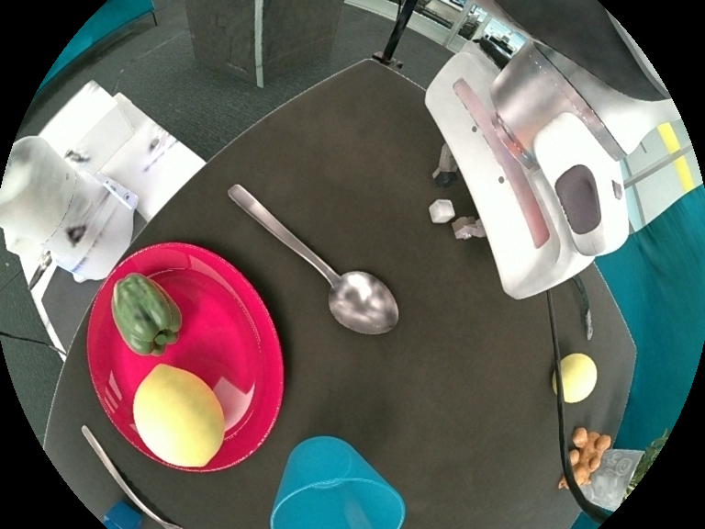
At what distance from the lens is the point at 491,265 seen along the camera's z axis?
24.9cm

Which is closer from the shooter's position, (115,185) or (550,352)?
(550,352)

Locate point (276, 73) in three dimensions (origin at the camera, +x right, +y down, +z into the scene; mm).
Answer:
(-375, -944, 938)

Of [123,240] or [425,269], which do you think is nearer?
[425,269]

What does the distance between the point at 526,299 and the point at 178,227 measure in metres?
0.384

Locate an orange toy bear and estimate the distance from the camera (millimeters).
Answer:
[576, 435], 209 millimeters

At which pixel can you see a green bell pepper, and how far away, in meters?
(140,299), 0.123 meters

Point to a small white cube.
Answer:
[441,208]

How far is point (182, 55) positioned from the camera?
0.913 meters

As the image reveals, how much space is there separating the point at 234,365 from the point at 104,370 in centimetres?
13.5

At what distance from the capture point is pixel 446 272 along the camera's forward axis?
0.232 metres

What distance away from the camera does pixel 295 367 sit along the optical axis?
7.12 inches

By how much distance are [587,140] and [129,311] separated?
0.879 ft

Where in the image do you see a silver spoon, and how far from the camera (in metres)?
(348, 298), 0.203 metres

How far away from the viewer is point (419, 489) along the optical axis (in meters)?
0.168

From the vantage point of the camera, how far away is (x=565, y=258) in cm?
9.9

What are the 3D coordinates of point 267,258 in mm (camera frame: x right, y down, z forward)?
(-70, -5, 198)

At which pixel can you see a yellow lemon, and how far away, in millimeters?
[184,404], 106 millimeters

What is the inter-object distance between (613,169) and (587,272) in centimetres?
37.7

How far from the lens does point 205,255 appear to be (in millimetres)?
168

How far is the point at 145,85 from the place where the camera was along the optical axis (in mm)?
807
